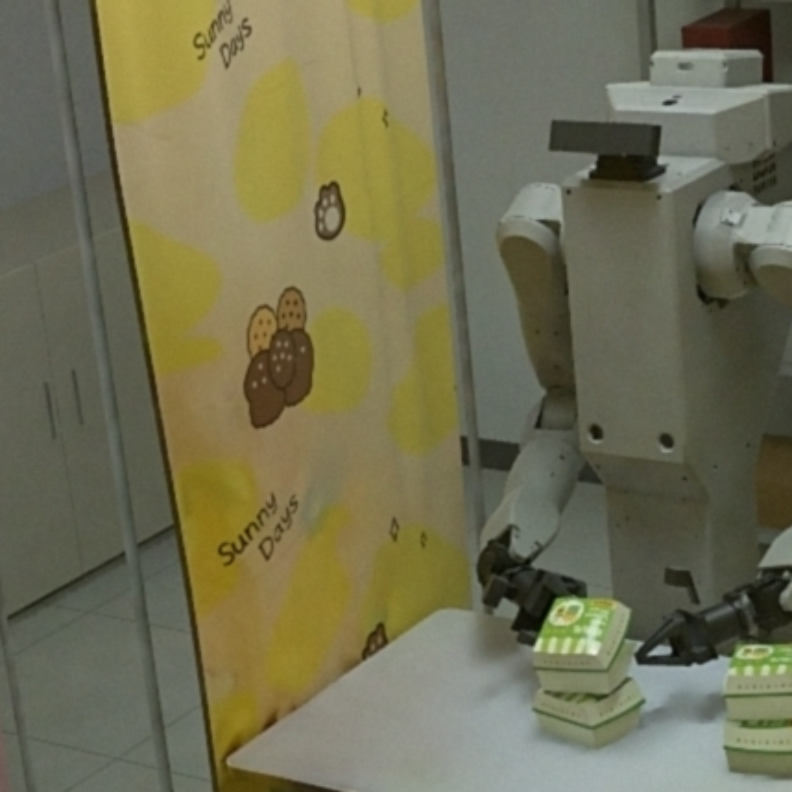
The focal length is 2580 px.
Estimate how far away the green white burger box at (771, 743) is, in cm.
365.9
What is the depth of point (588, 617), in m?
3.663
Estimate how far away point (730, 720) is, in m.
3.551
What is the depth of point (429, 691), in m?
3.914
